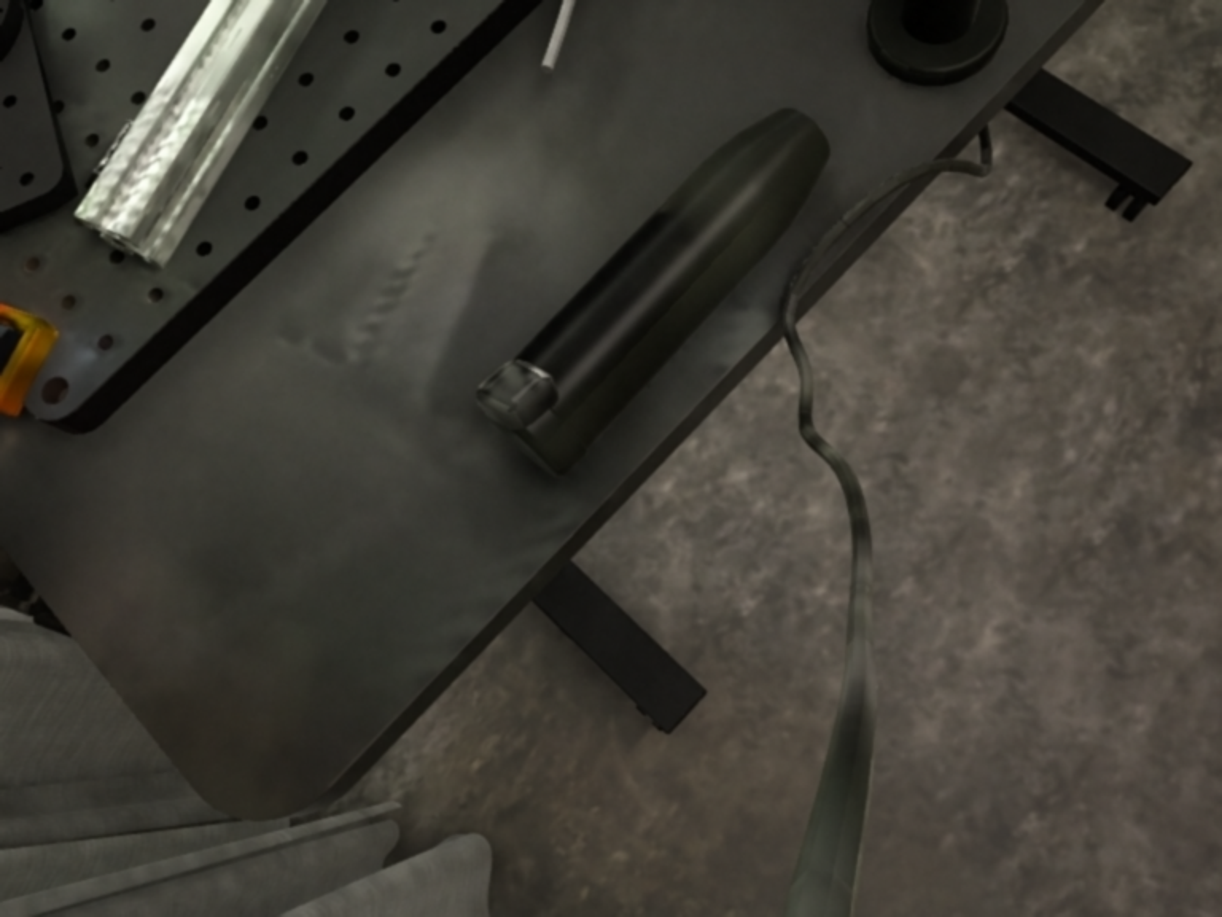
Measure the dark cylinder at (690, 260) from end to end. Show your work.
Real size ≈ 15.1 cm
Opposite edges: (511, 442), (821, 129)
Apparent size = sqrt((821 - 511)^2 + (442 - 129)^2) = 441 px
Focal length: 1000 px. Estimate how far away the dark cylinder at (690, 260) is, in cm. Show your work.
Distance from the camera = focal length * real size / apparent size = 1000 * 15.1 / 441 = 34.2 cm
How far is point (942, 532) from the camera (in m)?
1.278
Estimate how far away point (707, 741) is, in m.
1.238
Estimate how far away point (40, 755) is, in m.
0.927
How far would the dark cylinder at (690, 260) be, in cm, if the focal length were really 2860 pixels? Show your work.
Distance from the camera = focal length * real size / apparent size = 2860 * 15.1 / 441 = 97.9 cm
